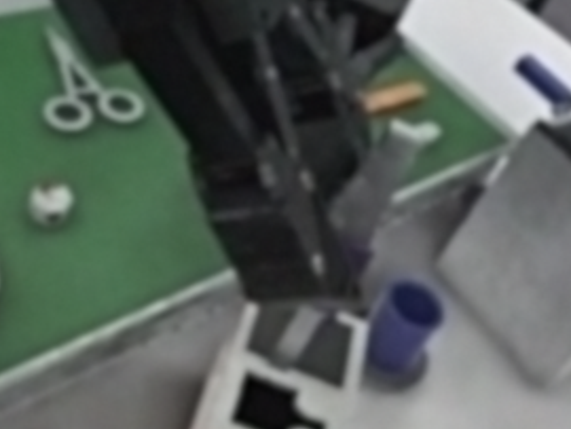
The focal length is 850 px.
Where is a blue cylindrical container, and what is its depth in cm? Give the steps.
Position in the image: (421, 313)
Endpoints: (374, 388), (410, 279)
Span in pixels = √((410 - 374)² + (388 - 279)²) = 115 px
True span ≈ 6.7 cm
Depth = focal length · true span / span in pixels = 850 · 6.7 / 115 = 49.5 cm
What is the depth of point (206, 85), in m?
0.228
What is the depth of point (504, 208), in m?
0.536
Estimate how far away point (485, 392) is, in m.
0.526
